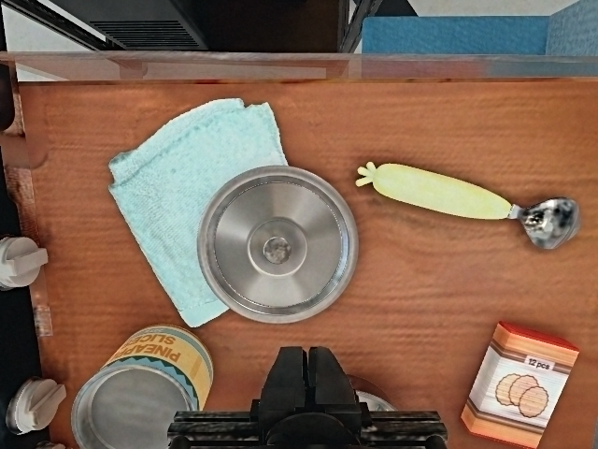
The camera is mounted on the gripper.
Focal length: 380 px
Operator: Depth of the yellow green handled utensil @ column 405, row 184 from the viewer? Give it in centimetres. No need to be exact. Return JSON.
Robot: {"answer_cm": 22}
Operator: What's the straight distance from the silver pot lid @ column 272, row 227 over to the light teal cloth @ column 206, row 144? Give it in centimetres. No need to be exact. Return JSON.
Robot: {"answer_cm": 6}
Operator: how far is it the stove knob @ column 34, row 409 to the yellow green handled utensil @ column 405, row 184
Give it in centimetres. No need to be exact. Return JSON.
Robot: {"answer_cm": 26}
